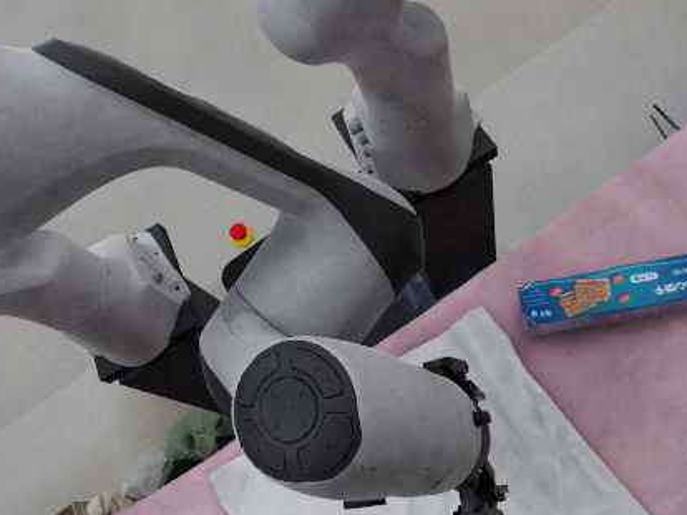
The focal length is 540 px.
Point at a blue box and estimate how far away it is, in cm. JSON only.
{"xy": [601, 294], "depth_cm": 60.9}
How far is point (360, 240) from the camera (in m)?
0.323
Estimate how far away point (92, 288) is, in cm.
66.3
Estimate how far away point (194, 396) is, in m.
0.979
